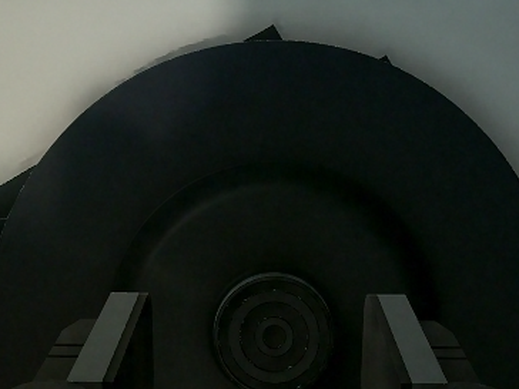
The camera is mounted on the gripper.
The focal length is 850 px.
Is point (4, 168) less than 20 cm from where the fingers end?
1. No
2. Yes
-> 2.
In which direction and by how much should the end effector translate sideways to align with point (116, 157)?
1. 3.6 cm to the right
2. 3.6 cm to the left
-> 2.
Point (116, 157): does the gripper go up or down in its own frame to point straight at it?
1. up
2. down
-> 1.
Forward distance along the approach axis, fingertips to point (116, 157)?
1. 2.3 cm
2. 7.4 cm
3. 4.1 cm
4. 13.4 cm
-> 2.
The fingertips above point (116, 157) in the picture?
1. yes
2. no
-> 2.
